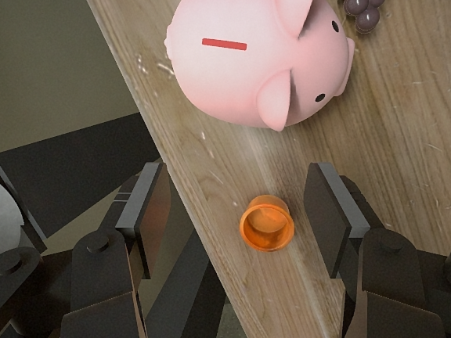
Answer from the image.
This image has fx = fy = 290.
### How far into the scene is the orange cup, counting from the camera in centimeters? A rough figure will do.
35 cm

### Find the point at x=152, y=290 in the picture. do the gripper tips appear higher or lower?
higher

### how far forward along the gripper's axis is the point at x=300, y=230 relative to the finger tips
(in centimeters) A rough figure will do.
16 cm

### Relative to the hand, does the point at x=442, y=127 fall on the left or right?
right

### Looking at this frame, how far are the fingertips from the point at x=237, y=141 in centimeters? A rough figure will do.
22 cm

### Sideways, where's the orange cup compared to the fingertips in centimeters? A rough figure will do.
5 cm to the right

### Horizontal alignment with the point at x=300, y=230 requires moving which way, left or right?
right

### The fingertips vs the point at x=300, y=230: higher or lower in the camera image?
higher

